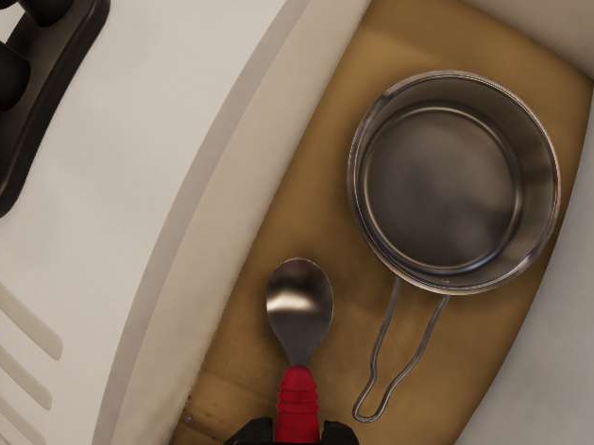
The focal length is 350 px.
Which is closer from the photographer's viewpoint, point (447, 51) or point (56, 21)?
point (56, 21)

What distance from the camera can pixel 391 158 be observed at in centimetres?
15.9

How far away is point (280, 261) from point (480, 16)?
177 millimetres

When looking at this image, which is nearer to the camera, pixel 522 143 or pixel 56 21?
pixel 56 21

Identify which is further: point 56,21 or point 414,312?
point 414,312

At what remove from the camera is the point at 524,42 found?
154 millimetres

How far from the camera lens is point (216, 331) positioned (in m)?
0.170

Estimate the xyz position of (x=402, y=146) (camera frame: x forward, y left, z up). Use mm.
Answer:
(159, -50, 36)

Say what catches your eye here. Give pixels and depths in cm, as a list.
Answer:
- red handled spoon (290, 288): 15.3 cm
- silver metal pot (465, 177): 15.6 cm

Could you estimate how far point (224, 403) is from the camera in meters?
0.168

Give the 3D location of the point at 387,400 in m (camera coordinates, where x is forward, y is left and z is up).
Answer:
(0.130, -0.037, -0.075)

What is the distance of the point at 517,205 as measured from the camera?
5.95 inches

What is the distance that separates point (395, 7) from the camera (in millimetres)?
162

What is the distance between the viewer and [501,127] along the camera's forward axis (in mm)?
149

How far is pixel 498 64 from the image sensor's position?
15.6cm

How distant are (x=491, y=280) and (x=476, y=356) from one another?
5.6cm

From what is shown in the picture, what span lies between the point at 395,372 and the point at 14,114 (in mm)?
185

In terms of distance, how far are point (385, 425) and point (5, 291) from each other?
17.8 cm
